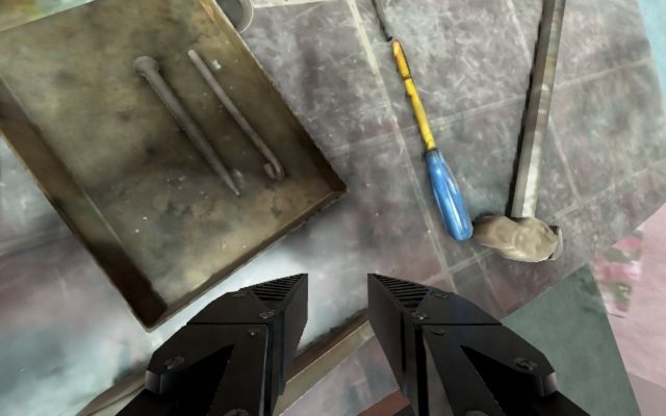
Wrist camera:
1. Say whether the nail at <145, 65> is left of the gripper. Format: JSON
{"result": true}
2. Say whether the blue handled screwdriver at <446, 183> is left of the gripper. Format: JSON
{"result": false}
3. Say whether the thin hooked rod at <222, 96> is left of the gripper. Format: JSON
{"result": true}
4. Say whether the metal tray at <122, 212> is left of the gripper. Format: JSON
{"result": true}
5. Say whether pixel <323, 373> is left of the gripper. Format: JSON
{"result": true}
